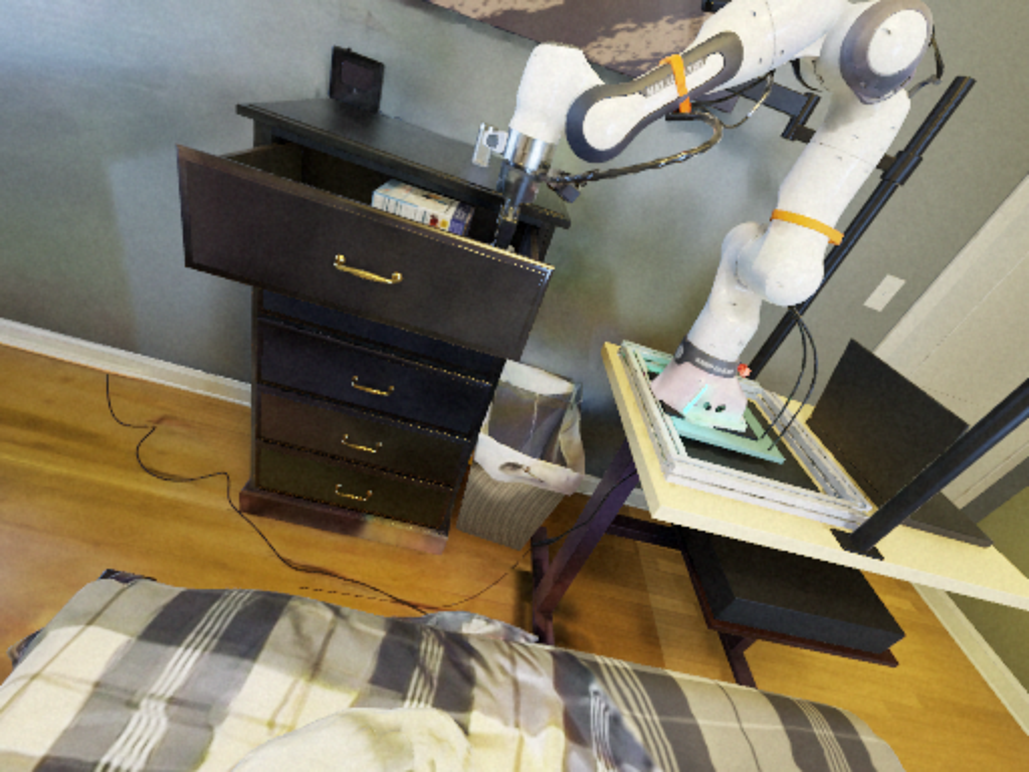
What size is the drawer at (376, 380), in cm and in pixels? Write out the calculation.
Physical span ~ 58.9 cm
Edge pixels: (257, 348), (482, 409)
Apparent span = sqrt((482 - 257)**2 + (409 - 348)**2) = 233 px
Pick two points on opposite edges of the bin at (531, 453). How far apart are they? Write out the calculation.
Physical span ~ 66.8 cm
Edge pixels: (501, 544), (558, 374)
Apparent span = sqrt((558 - 501)**2 + (544 - 374)**2) = 179 px
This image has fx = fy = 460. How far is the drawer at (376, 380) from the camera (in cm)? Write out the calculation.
Depth = focal length * physical span / apparent span = 460 * 58.9 / 233 = 116.3 cm
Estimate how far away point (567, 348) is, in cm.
168.8
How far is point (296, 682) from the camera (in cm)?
65.4
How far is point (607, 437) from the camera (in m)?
1.913
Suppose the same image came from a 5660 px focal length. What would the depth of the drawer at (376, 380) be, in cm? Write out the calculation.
Depth = focal length * physical span / apparent span = 5660 * 58.9 / 233 = 1430.8 cm
